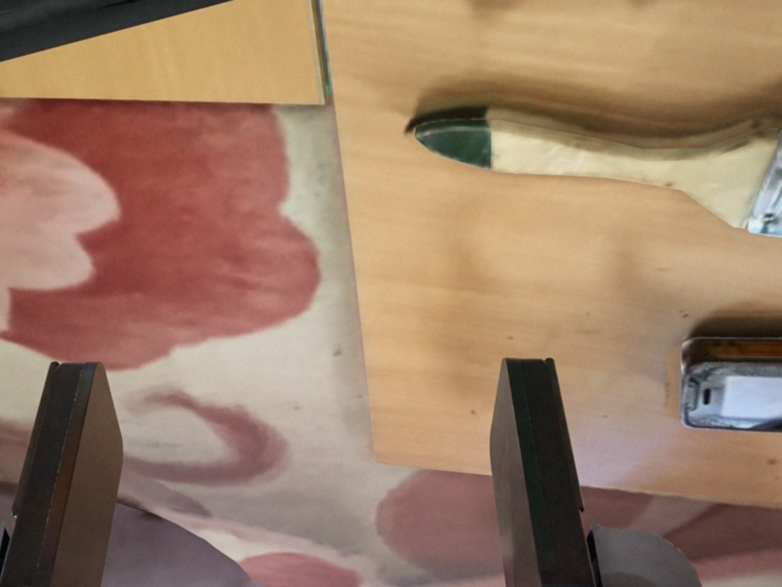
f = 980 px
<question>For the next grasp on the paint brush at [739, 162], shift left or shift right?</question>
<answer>Right</answer>
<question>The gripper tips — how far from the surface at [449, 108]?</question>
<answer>24.6 centimetres</answer>
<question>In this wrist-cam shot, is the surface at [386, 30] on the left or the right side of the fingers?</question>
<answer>Right</answer>
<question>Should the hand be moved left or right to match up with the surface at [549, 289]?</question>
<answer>Right</answer>
